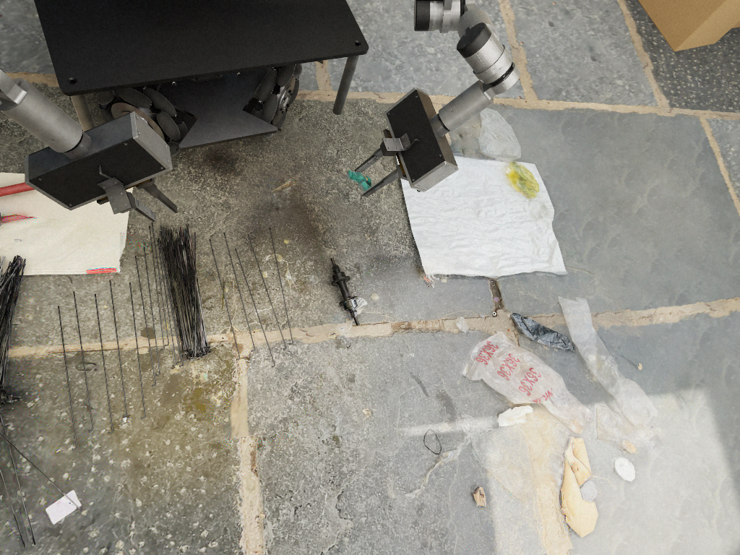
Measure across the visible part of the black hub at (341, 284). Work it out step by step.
Physical span: about 15.4 cm
Edge pixels: (332, 258), (357, 325)
Span in pixels = sqrt((357 - 332)^2 + (325 - 258)^2) = 72 px
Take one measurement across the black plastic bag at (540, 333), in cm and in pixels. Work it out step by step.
Physical span: about 16.3 cm
Edge pixels: (511, 319), (575, 350)
Span in pixels = sqrt((575 - 511)^2 + (350 - 319)^2) = 71 px
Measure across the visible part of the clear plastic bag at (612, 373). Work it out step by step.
Physical span: about 32.1 cm
Edge pixels: (564, 298), (645, 424)
Span in pixels = sqrt((645 - 564)^2 + (424 - 298)^2) = 150 px
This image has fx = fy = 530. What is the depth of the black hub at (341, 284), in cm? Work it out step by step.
Depth = focal length * physical span / span in pixels = 530 * 15.4 / 72 = 113.4 cm
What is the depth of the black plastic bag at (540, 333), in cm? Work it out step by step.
Depth = focal length * physical span / span in pixels = 530 * 16.3 / 71 = 121.7 cm
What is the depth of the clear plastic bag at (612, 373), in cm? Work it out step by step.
Depth = focal length * physical span / span in pixels = 530 * 32.1 / 150 = 113.4 cm
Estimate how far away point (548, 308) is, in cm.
124.2
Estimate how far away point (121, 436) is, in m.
0.922
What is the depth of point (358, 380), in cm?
106.4
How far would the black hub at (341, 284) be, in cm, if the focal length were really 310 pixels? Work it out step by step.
Depth = focal length * physical span / span in pixels = 310 * 15.4 / 72 = 66.3 cm
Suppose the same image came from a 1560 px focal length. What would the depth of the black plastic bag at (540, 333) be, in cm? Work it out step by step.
Depth = focal length * physical span / span in pixels = 1560 * 16.3 / 71 = 358.1 cm
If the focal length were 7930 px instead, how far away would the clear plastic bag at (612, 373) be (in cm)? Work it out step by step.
Depth = focal length * physical span / span in pixels = 7930 * 32.1 / 150 = 1697.0 cm
